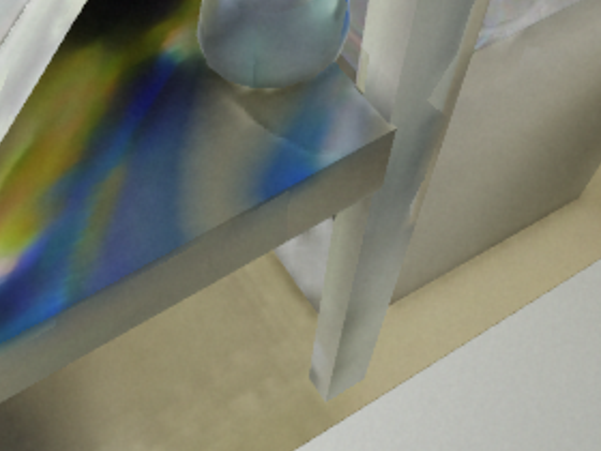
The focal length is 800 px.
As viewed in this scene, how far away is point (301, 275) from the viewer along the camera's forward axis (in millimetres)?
900

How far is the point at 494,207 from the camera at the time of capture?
852 mm

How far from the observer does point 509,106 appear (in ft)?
2.181

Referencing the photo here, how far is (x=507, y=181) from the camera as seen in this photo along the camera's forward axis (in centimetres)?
81.0

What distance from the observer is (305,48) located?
425 millimetres

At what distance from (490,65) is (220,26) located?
242 millimetres

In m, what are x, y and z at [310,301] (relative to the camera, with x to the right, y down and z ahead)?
(0.008, 0.083, 0.920)

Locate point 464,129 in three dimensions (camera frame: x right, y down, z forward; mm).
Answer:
(126, -76, 652)

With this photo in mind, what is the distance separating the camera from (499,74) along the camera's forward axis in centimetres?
60.6

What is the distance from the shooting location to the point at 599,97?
76.5 cm

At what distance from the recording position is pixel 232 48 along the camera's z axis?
42.2cm

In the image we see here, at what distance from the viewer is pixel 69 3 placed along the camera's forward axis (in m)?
0.415

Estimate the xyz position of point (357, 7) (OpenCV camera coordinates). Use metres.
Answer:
(0.040, -0.155, 0.573)
